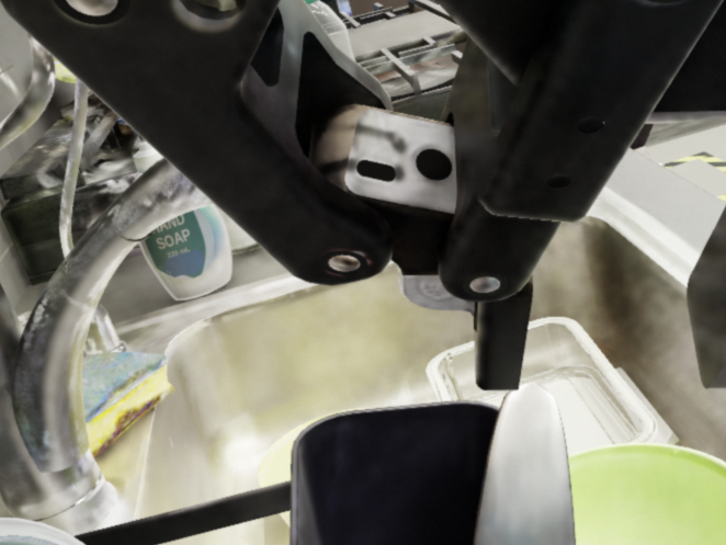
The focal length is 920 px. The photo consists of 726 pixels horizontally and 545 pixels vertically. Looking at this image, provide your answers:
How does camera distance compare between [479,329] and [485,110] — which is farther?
[479,329]

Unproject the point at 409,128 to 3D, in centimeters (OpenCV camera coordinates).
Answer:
(0.6, -1.9, 12.2)

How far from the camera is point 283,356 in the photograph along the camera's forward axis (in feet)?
2.568

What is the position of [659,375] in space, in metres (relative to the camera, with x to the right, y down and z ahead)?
(0.229, 0.080, 0.693)

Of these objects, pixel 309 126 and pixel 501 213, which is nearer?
pixel 501 213

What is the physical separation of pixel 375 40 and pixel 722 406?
0.821 m

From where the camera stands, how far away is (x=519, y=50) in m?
0.086

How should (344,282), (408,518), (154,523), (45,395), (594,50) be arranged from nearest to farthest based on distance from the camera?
1. (594,50)
2. (344,282)
3. (408,518)
4. (154,523)
5. (45,395)

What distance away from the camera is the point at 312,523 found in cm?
22.4

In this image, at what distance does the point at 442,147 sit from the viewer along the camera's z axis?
0.401ft

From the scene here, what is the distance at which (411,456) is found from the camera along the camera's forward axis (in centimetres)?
24.3

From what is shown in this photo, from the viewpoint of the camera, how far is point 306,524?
0.212 meters

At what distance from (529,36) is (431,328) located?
0.711 metres

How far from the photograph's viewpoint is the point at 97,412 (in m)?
0.593

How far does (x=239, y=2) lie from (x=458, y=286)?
52mm

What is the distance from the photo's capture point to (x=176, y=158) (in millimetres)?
98

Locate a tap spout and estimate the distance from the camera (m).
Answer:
(166, 197), 0.407 m

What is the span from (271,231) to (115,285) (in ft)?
2.693

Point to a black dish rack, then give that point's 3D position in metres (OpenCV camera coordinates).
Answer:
(135, 529), at (-0.067, 0.076, 0.277)
